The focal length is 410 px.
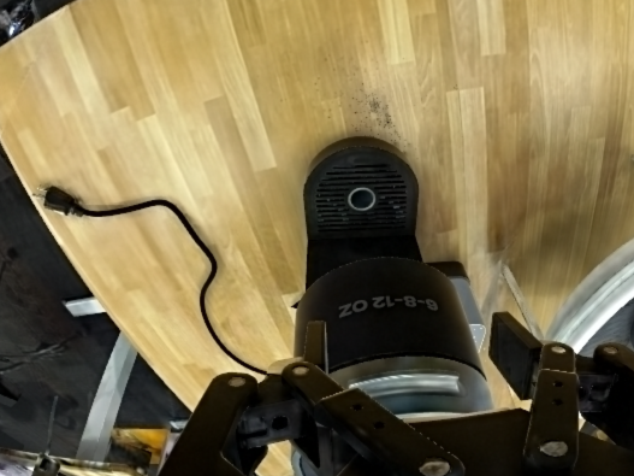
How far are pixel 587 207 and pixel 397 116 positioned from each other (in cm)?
29.4

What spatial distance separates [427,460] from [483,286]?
0.52m

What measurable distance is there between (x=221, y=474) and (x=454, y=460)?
1.87 inches

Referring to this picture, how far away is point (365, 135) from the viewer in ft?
1.35

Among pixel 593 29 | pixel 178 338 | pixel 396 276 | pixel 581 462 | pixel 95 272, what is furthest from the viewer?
pixel 178 338

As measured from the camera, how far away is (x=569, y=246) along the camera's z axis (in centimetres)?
49.5

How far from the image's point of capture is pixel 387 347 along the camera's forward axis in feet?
0.65

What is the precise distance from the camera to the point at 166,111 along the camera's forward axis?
0.40 m

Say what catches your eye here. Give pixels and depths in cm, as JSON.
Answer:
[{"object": "black coffee maker", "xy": [365, 200], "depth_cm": 45.5}, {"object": "black power cord", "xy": [58, 201], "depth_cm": 43.6}]

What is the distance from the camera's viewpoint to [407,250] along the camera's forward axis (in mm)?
429

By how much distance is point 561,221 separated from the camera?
1.541 ft

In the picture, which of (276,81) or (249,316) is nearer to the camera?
(276,81)

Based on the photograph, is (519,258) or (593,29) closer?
(593,29)

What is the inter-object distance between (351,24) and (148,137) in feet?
0.80

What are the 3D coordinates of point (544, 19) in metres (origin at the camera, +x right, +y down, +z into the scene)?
(0.222, -0.221, 0.323)

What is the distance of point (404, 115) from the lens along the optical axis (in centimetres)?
39.6

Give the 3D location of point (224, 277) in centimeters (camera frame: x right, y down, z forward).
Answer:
(-12.3, 5.2, 53.2)

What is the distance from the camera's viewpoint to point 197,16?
0.34 meters
